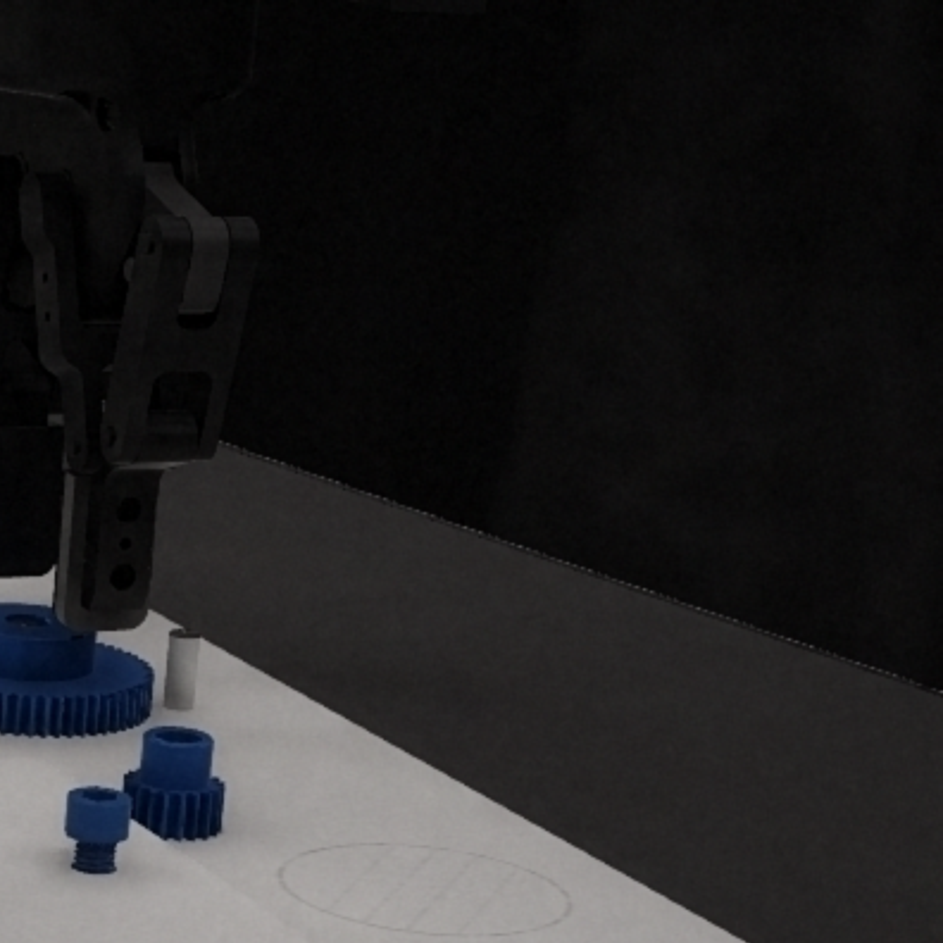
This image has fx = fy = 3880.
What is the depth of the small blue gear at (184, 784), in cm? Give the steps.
Actual size: about 2.2 cm
Opposite edges: (124, 778), (226, 789)
Size in pixels = sqrt((226 - 124)^2 + (789 - 778)^2) = 103 px
Depth = focal length * actual size / size in pixels = 3880 * 2.2 / 103 = 82.9 cm
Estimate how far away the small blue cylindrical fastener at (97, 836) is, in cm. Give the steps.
Actual size: about 1.8 cm
Opposite edges: (97, 785), (97, 873)
Size in pixels = 873 - 785 = 88 px
Depth = focal length * actual size / size in pixels = 3880 * 1.8 / 88 = 79.4 cm
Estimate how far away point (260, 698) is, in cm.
95.9
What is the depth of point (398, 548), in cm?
117.3
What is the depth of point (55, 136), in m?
0.895
